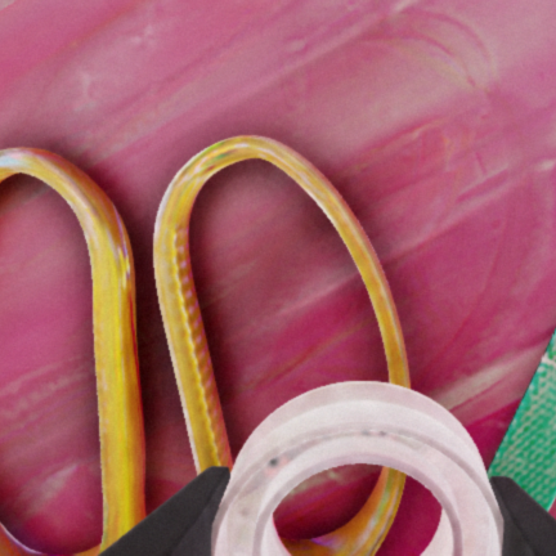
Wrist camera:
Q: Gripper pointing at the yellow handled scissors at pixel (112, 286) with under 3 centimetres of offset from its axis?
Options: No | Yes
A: No
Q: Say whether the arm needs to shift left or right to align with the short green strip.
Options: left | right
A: right
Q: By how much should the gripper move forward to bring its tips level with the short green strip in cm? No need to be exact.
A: 4 centimetres
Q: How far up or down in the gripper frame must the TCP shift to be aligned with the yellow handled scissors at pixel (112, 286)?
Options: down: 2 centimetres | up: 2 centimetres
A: up: 2 centimetres
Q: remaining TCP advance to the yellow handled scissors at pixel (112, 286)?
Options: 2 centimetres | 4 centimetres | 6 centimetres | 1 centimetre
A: 4 centimetres
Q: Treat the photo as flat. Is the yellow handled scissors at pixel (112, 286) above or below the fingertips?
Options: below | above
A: above
